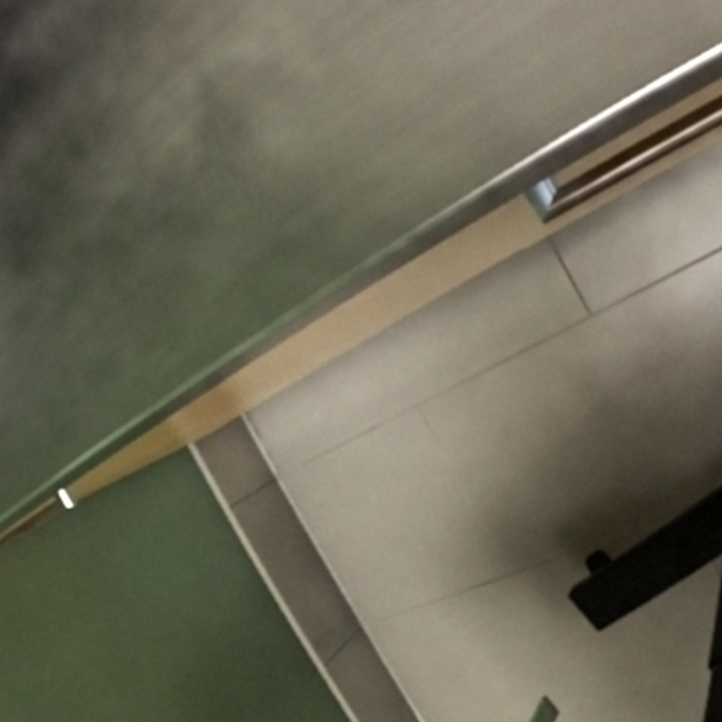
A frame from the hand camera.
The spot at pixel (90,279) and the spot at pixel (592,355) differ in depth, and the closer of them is the spot at pixel (90,279).
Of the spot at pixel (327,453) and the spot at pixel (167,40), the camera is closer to the spot at pixel (167,40).
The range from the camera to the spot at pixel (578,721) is 118.8cm.
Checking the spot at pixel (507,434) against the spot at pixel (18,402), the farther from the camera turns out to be the spot at pixel (507,434).
